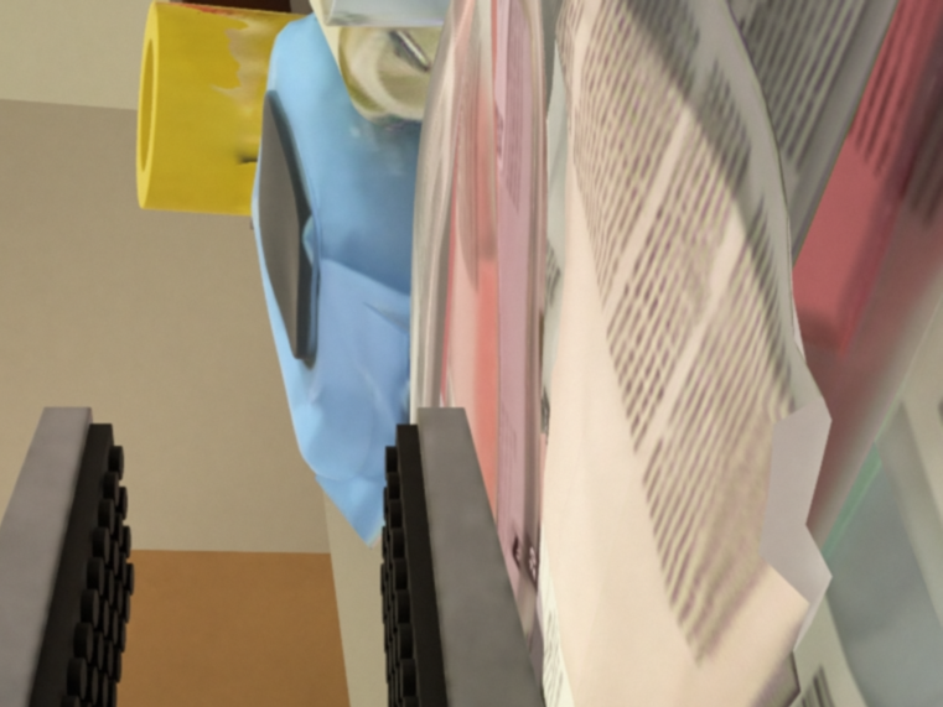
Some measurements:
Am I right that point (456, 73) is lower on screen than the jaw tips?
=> No
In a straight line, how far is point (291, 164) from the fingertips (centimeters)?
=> 42.2 centimeters
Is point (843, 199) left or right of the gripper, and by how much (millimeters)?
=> Right: 80 millimeters
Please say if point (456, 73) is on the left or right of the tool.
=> Right
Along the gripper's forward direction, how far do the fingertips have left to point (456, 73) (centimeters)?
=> 21.4 centimeters
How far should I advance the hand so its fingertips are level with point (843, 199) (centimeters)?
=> 7.3 centimeters
